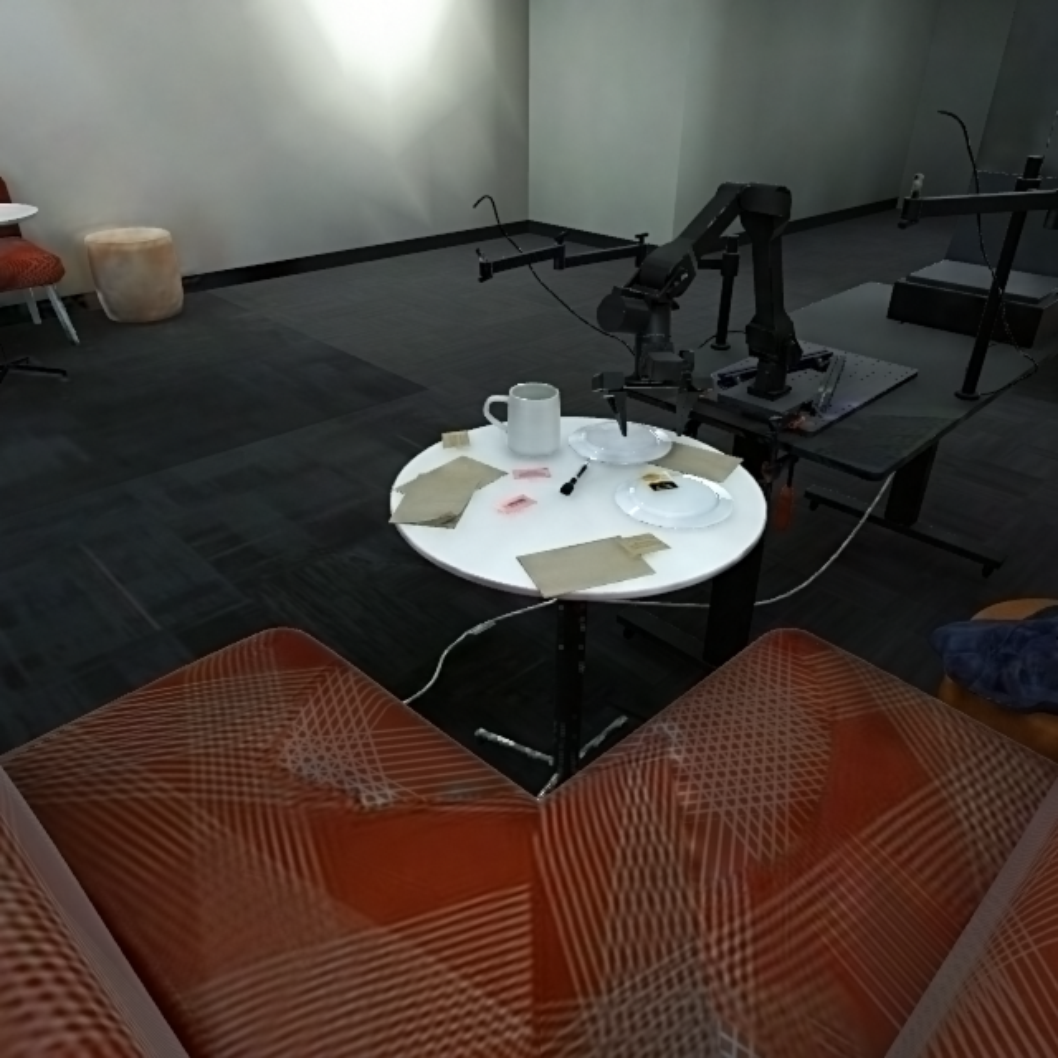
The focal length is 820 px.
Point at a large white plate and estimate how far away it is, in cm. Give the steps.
Pixel: (630, 447)
Endpoints: (568, 443), (670, 443)
Size in the image = 670 - 568 = 102 px
Physical size ≈ 18.4 cm
Depth = focal length · physical size / size in the image = 820 · 18.4 / 102 = 147.9 cm
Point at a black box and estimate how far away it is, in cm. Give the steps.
Pixel: (931, 301)
Endpoints: (932, 328), (941, 287)
Size in the image = √((941 - 932)² + (328 - 287)²) = 42 px
Physical size ≈ 9.9 cm
Depth = focal length · physical size / size in the image = 820 · 9.9 / 42 = 193.3 cm
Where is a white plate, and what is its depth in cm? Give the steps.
Pixel: (718, 503)
Endpoints: (614, 500), (732, 500)
Size in the image = 732 - 614 = 118 px
Physical size ≈ 18.6 cm
Depth = focal length · physical size / size in the image = 820 · 18.6 / 118 = 129.3 cm
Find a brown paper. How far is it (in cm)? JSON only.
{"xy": [719, 468], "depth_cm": 140.2}
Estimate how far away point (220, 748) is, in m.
1.197
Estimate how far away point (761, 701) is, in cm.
130.1
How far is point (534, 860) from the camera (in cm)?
103.0
